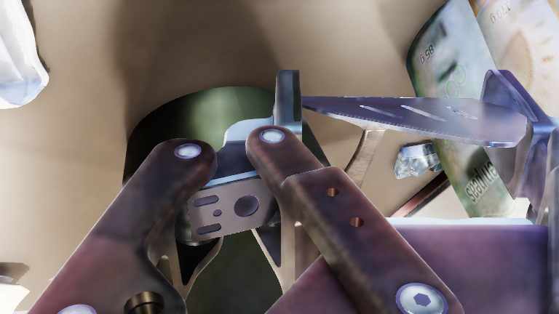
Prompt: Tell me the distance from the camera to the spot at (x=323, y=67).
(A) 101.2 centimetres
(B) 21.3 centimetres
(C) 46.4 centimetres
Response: (C) 46.4 centimetres

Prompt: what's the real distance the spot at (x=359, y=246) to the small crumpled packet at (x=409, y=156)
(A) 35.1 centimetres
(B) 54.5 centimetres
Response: (B) 54.5 centimetres

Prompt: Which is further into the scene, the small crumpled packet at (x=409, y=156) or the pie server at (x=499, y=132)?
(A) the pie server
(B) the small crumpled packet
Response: (B) the small crumpled packet

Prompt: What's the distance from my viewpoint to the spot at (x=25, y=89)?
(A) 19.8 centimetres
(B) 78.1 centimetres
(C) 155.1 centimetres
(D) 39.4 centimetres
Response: (D) 39.4 centimetres

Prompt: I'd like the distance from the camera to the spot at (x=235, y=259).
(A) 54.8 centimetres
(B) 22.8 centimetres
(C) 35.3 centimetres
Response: (C) 35.3 centimetres

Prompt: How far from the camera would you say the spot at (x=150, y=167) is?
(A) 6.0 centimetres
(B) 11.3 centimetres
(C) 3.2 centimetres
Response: (B) 11.3 centimetres

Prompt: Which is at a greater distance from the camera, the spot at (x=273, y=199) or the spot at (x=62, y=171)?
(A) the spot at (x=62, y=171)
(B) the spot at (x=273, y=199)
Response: (A) the spot at (x=62, y=171)

